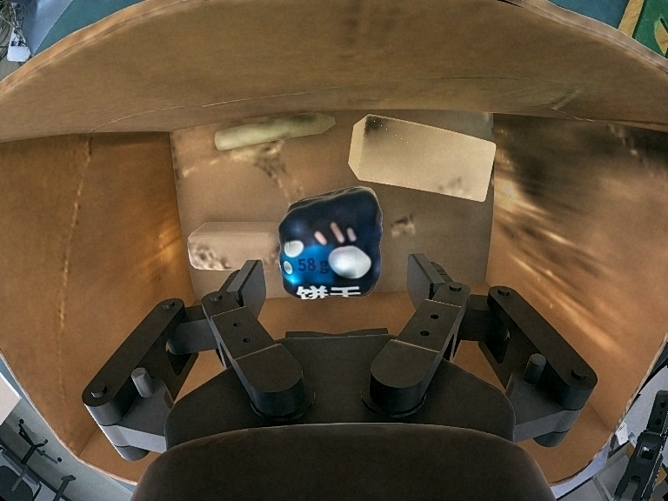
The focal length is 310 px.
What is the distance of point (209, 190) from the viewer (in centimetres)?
18.9

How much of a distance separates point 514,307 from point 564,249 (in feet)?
0.209

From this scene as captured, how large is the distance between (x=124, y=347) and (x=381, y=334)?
80 mm

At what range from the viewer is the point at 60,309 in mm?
90

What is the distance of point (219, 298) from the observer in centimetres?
10.7

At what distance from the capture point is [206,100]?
0.313 ft

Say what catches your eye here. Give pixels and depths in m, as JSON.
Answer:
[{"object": "blue packet", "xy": [346, 265], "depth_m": 0.161}, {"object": "stick", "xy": [225, 136], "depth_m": 0.165}, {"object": "rectangular block", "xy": [448, 157], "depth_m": 0.112}]

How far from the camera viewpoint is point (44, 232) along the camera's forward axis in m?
0.083

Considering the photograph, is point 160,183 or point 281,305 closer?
point 160,183

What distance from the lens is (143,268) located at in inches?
6.04

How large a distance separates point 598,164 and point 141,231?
231 mm

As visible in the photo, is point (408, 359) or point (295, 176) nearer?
point (408, 359)

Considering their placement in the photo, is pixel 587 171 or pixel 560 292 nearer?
pixel 587 171

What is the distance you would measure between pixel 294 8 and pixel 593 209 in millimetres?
138

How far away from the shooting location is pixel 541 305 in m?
0.142

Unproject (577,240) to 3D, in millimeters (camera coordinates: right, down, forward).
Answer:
(114, -5, 113)

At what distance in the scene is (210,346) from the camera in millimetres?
108

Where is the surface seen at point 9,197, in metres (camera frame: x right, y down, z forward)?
(-0.115, -0.019, 0.064)
